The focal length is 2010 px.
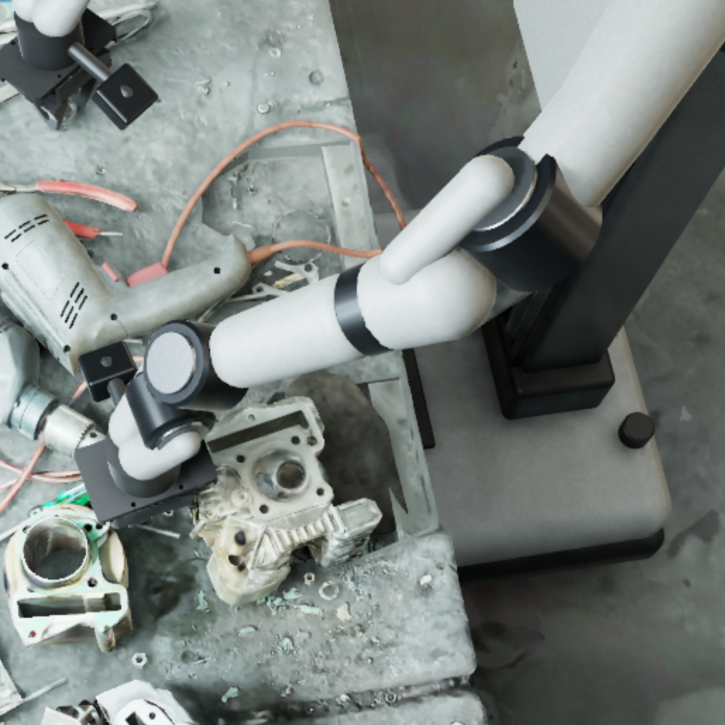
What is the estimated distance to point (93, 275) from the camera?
175.2cm

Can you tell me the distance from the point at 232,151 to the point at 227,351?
47.8 centimetres

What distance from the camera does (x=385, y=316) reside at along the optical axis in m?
1.342

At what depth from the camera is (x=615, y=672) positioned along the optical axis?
8.539 ft

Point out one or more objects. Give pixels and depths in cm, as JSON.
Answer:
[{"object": "grey power drill", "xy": [76, 298], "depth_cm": 173.8}, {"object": "engine cylinder block", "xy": [100, 586], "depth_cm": 163.0}]

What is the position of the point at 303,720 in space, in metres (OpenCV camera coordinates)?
(-0.049, 0.296, 1.676)

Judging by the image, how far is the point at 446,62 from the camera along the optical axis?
114.99 inches

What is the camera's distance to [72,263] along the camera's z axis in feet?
5.731

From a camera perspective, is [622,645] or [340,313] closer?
[340,313]

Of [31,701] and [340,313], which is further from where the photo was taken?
[31,701]

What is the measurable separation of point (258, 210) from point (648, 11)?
2.142 ft

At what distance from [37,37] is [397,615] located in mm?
581

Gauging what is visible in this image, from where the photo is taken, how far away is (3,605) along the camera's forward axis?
5.558 feet

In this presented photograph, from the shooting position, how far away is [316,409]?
1793mm

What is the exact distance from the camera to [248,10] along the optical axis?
1.923 m

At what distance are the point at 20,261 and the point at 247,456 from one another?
0.272 meters

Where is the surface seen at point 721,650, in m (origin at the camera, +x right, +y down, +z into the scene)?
(0.465, 0.374, 2.634)

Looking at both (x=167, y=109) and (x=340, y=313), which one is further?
(x=167, y=109)
